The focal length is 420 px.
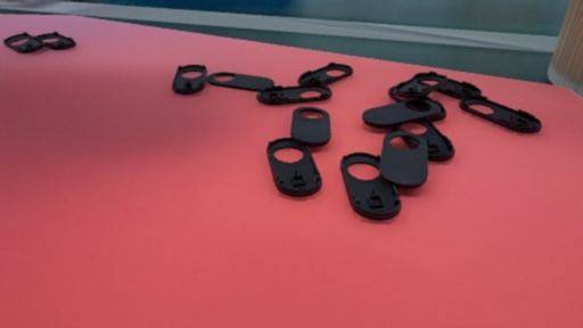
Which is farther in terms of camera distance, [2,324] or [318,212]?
[318,212]

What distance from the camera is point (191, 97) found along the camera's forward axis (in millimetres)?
180

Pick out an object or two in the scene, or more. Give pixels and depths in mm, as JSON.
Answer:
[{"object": "black shell", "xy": [306, 133], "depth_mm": 145}]

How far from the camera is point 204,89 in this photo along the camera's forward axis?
188mm

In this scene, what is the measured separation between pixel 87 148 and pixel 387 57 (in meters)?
0.19

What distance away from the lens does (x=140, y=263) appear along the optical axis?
0.10 m

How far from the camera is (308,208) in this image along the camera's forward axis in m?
0.12

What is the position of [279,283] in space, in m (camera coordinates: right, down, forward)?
(-0.003, 0.027, 0.095)

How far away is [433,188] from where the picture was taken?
0.13 meters

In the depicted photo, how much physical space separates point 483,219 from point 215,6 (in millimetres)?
355

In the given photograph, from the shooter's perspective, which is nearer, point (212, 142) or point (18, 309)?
point (18, 309)

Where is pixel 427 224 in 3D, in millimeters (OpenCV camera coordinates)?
(36, 16, 112)

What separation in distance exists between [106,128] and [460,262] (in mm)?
128

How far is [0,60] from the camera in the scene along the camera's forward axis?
0.22m

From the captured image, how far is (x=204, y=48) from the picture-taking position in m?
0.24

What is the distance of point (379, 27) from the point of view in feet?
1.06

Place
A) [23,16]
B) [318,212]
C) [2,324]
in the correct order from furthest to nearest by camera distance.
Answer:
[23,16], [318,212], [2,324]

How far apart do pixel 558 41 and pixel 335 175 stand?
0.17 metres
